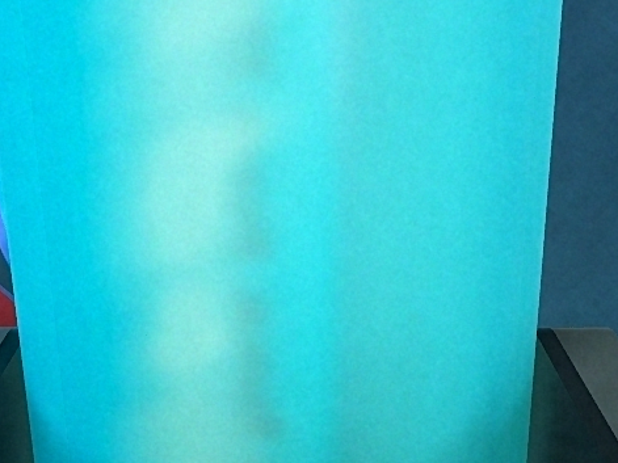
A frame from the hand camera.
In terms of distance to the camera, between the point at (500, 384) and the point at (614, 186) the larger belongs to the point at (614, 186).
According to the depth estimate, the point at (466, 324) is 6.2 cm from the camera.
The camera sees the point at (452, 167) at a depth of 5.8 cm.
